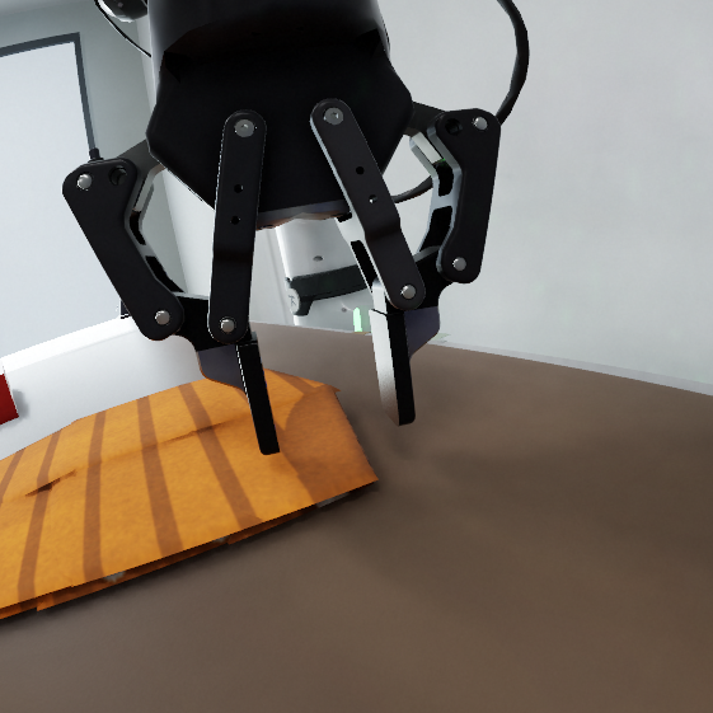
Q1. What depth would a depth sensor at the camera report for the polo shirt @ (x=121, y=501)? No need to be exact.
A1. 6 inches

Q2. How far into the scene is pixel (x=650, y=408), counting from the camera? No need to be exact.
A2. 7 inches

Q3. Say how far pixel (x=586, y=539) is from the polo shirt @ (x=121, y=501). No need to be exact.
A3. 6 inches

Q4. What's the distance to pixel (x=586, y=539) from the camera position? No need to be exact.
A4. 4 inches

